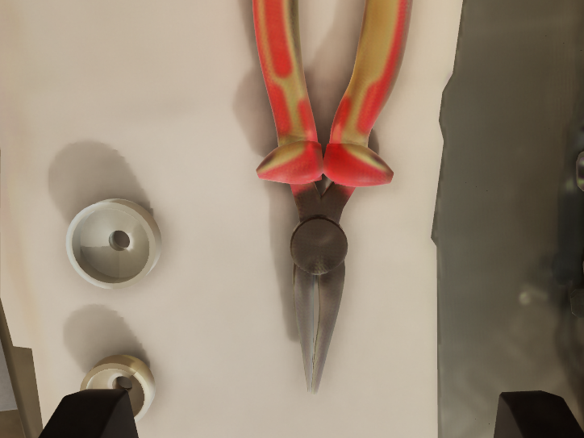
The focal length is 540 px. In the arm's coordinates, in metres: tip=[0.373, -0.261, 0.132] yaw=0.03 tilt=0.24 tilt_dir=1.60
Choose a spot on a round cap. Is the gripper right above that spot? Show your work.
Round cap: pixel (98, 239)
Spot straight below the gripper: (316, 261)
Offset right in the picture ≈ -0.074 m
Offset up in the picture ≈ 0.005 m
Picture right, in the arm's axes = (cos(yaw), sin(yaw)) = (cos(0.03), sin(0.03)) = (1.000, 0.030)
Picture up, in the arm's axes = (-sin(yaw), cos(yaw)) = (-0.030, 1.000)
Move = offset right · picture right + offset up · picture up = -0.074 · (1.000, 0.030) + 0.005 · (-0.030, 1.000) = (-0.074, 0.003) m
New position = tip + move = (0.373, -0.261) + (-0.074, 0.003) = (0.299, -0.258) m
Length of the move = √((-0.074)² + 0.003²) = 0.074 m
Lined up (within 0.02 m)? 0.074 ≥ 0.02, so no
